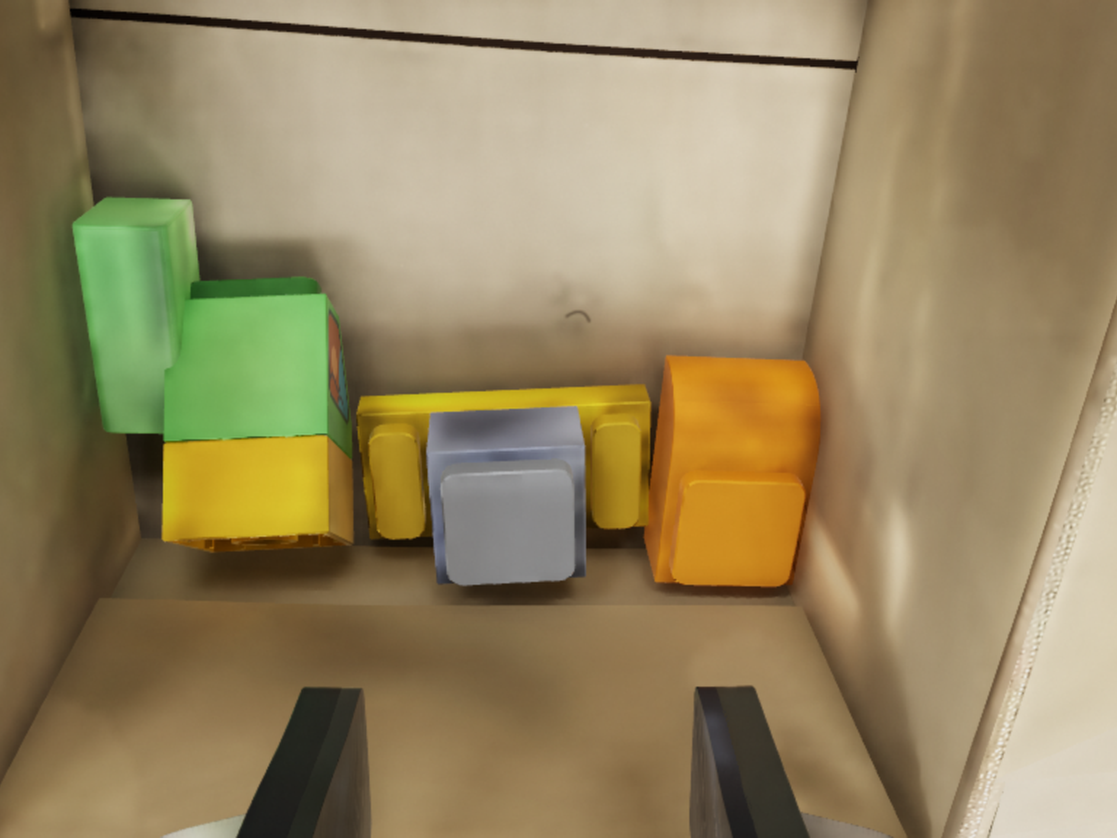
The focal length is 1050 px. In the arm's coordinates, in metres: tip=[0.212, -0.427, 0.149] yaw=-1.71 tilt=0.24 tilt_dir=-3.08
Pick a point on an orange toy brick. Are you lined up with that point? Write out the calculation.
Orange toy brick: at (720, 450)
Going straight down, the gripper lands at: (511, 454)
Offset right in the picture ≈ 0.044 m
Offset up in the picture ≈ -0.006 m
Picture right, in the arm's axes = (cos(yaw), sin(yaw)) = (cos(-1.71), sin(-1.71)) = (-0.139, -0.990)
Picture up, in the arm's axes = (-sin(yaw), cos(yaw)) = (0.990, -0.139)
Move = offset right × picture right + offset up × picture up = 0.044 × (-0.139, -0.990) + (-0.006) × (0.990, -0.139) = (-0.012, -0.043) m
New position = tip + move = (0.212, -0.427) + (-0.012, -0.043) = (0.200, -0.470) m
Distance to move = √((-0.012)² + (-0.043)²) = 0.045 m
Lined up (within 0.02 m)? 0.045 ≥ 0.02, so no
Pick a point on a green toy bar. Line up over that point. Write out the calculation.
Green toy bar: at (125, 332)
Going straight down, the gripper lands at: (511, 454)
Offset right in the picture ≈ -0.074 m
Offset up in the picture ≈ 0.025 m
Picture right, in the arm's axes = (cos(yaw), sin(yaw)) = (cos(-1.71), sin(-1.71)) = (-0.139, -0.990)
Picture up, in the arm's axes = (-sin(yaw), cos(yaw)) = (0.990, -0.139)
Move = offset right × picture right + offset up × picture up = -0.074 × (-0.139, -0.990) + 0.025 × (0.990, -0.139) = (0.035, 0.070) m
New position = tip + move = (0.212, -0.427) + (0.035, 0.070) = (0.247, -0.357) m
Distance to move = √(0.035² + 0.070²) = 0.078 m
Lined up before the move (within 0.02 m)? 0.078 ≥ 0.02, so no
